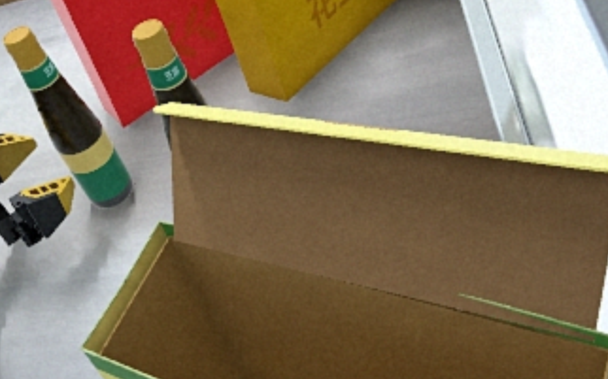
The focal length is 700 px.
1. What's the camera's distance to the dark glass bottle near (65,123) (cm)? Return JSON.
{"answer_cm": 76.4}
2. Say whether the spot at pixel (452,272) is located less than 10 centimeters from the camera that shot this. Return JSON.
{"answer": false}
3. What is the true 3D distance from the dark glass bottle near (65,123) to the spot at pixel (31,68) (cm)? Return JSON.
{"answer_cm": 7.6}
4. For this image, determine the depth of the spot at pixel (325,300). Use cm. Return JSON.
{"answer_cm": 40.9}
